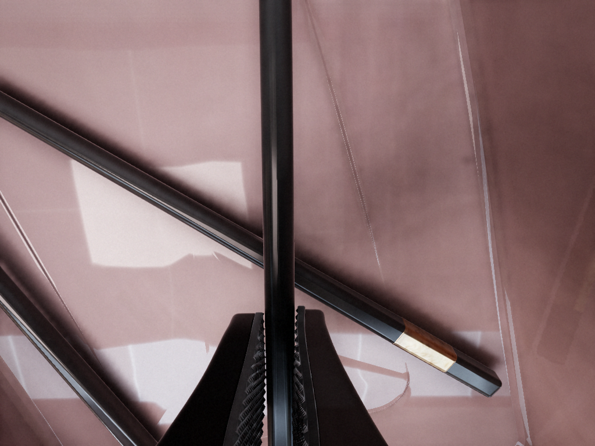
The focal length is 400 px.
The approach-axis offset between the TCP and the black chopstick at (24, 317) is 1.8 cm.
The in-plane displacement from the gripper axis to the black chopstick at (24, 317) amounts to 7.5 cm left and 1.1 cm down.
